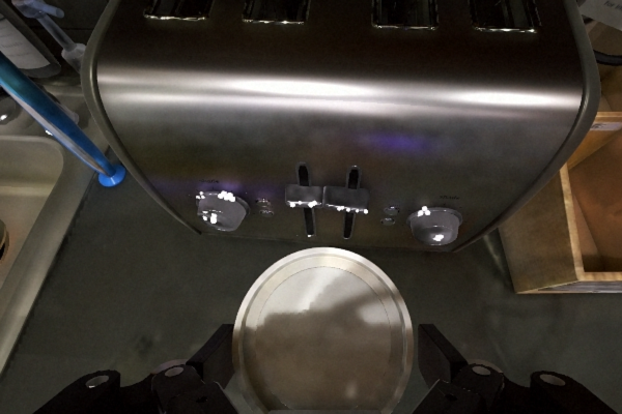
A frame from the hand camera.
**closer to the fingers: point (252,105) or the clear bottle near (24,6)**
point (252,105)

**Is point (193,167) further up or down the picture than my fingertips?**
up

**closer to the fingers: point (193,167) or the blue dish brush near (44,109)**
point (193,167)

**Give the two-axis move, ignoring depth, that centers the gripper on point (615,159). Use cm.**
28.9 to the right and 11.2 up

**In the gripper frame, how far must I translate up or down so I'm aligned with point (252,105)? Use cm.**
12.2 up

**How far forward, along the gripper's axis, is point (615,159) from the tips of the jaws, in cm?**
14.2

